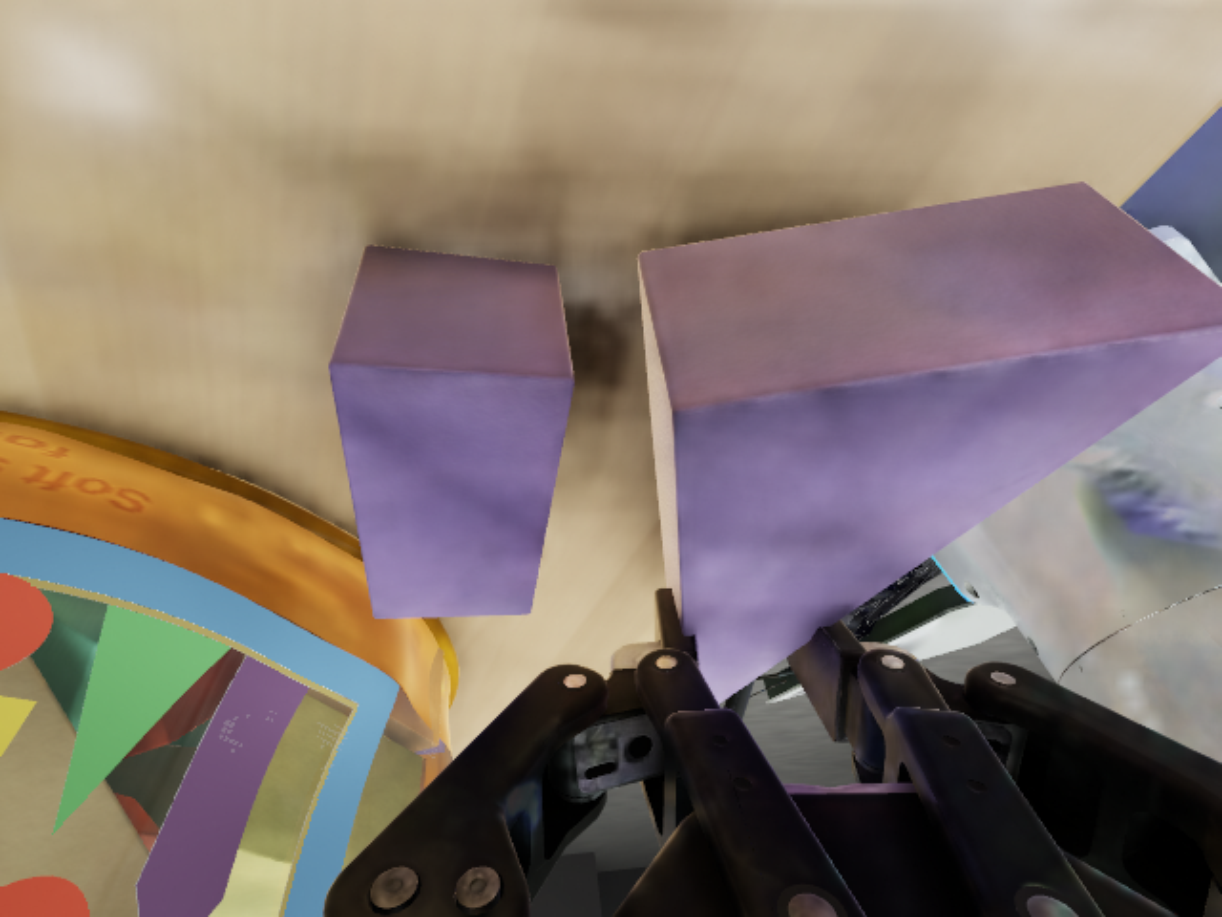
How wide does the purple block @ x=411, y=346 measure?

3.7 cm

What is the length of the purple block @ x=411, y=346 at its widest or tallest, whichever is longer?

8.2 cm

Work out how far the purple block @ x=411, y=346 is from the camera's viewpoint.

9.2 cm

